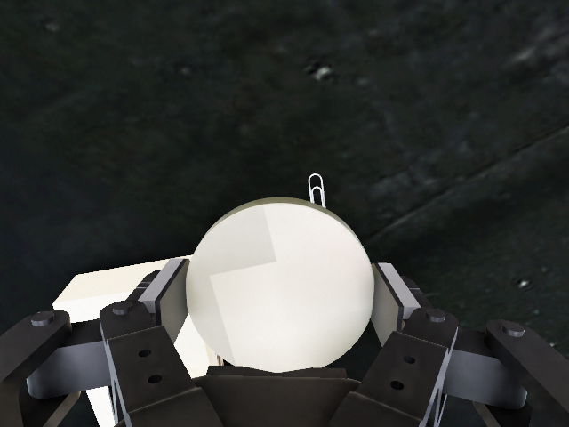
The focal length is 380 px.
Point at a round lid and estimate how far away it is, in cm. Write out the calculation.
Location: (276, 303)
Endpoints: (186, 285), (374, 285)
Size in pixels = 374 - 186 = 188 px
Actual size ≈ 7.1 cm
Depth = focal length × actual size / size in pixels = 380 × 7.1 / 188 = 14.4 cm
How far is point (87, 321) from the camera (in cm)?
10.7
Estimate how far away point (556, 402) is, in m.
0.075
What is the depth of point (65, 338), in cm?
9.8
